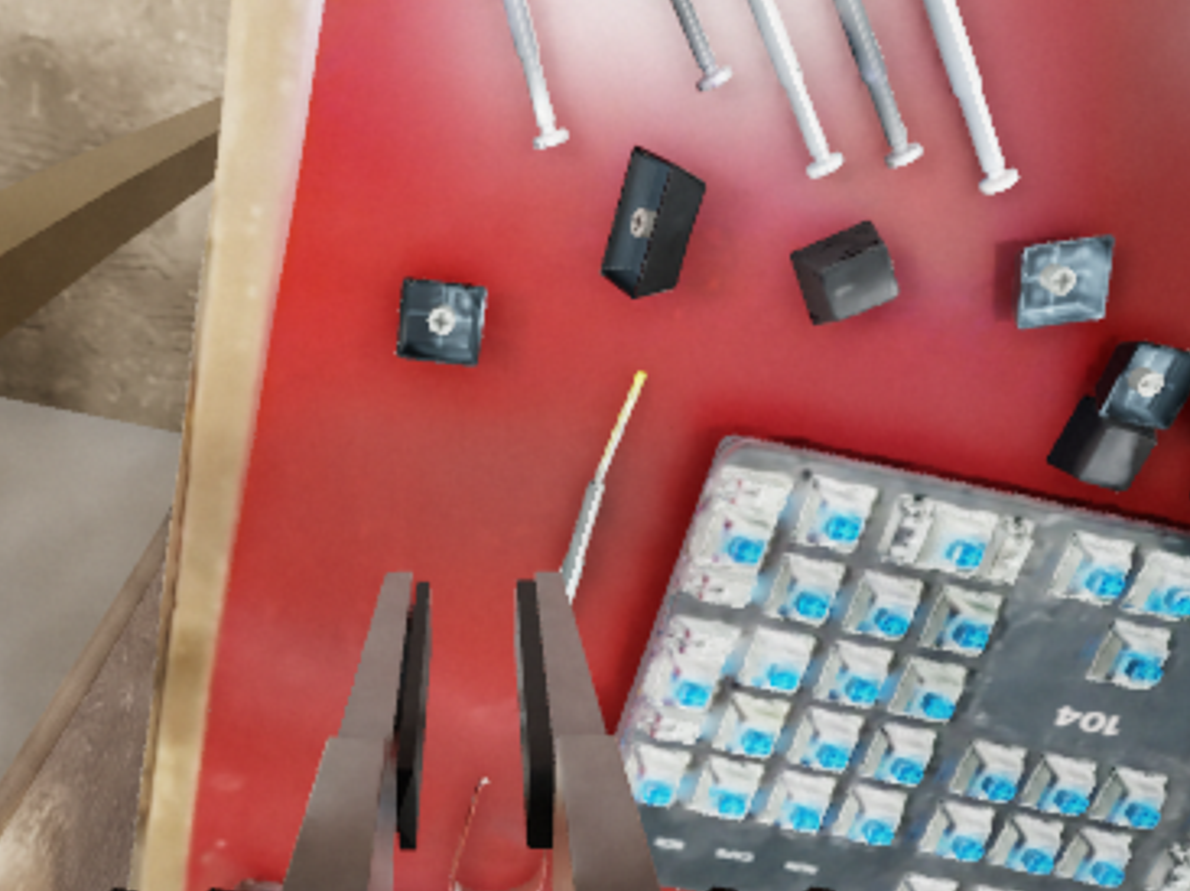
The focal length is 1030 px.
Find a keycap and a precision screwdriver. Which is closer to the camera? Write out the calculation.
Keycap: pixel (859, 281), depth ~ 21.4 cm
Precision screwdriver: pixel (593, 489), depth ~ 24.3 cm
Comparison: 21.4 < 24.3
Closer: keycap
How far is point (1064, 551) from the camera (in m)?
0.236
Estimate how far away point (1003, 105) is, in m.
0.208
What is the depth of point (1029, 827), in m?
0.264
